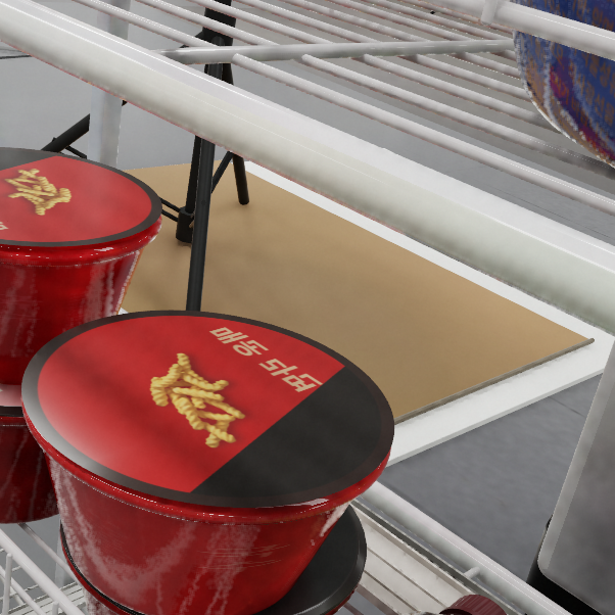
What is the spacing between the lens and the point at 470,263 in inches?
6.55

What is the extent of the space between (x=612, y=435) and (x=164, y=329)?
319 mm

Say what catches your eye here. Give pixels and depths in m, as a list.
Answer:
- white wire rack [464, 213]: 0.165 m
- black tripod stand [199, 187]: 1.513 m

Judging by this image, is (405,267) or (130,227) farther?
(405,267)

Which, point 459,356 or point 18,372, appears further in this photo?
point 459,356

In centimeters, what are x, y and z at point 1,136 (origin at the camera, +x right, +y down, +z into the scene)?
(-65.3, -36.5, 216.1)

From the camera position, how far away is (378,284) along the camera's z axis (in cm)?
175.0

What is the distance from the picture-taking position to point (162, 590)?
0.336 m

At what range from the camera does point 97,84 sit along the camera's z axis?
0.747 ft

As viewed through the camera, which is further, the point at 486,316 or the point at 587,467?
the point at 486,316

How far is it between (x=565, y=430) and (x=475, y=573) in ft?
3.185

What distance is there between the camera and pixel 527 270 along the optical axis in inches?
6.19

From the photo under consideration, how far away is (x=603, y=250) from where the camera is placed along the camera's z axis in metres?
0.152

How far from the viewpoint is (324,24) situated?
1.058 ft

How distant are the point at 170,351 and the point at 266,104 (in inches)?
7.85

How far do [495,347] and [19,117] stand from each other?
127.9 cm

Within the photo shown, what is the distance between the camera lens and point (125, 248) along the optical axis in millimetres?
426

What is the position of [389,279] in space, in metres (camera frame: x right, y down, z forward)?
(0.144, -0.049, 1.780)
